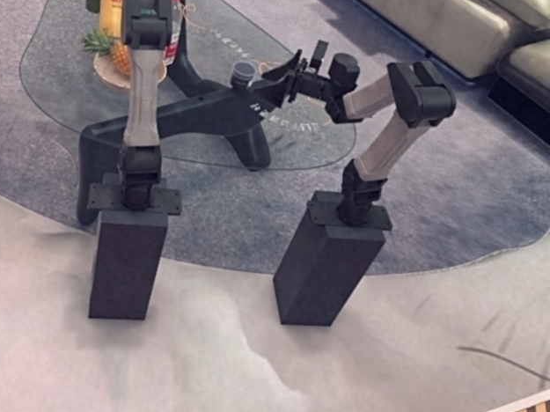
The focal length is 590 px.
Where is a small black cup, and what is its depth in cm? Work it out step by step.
Pixel: (241, 71)
Edge pixels: (237, 89), (247, 60)
Size in pixels = √((247 - 237)² + (89 - 60)²) = 31 px
True size ≈ 8.7 cm
Distance = focal length · true size / size in pixels = 590 · 8.7 / 31 = 165.6 cm
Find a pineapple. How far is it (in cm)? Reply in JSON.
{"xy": [121, 58], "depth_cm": 152.2}
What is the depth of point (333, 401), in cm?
143.5
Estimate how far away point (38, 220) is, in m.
1.646
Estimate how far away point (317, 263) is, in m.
1.380
